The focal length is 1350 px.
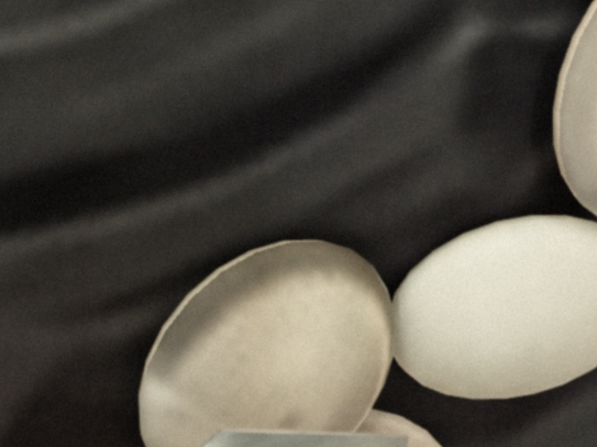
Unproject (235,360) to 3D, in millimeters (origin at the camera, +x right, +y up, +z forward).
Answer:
(-9, -21, 204)

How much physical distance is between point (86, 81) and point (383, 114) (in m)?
0.05

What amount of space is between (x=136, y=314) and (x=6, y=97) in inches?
1.56

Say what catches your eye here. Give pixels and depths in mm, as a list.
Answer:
- white round disc [554, 312]: 223 mm

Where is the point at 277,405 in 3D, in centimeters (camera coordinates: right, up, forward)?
(-0.3, -2.8, 21.0)

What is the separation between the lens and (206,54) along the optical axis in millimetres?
210

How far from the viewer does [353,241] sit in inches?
8.73

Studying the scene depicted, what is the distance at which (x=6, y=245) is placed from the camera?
7.82 inches

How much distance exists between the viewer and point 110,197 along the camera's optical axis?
0.683 feet

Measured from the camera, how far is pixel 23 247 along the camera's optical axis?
20.1 centimetres

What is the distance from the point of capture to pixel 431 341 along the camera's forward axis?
0.23 m

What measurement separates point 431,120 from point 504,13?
2.0cm

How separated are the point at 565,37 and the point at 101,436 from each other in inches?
3.86

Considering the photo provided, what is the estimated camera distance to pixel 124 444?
22.5cm

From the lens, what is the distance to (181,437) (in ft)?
0.68
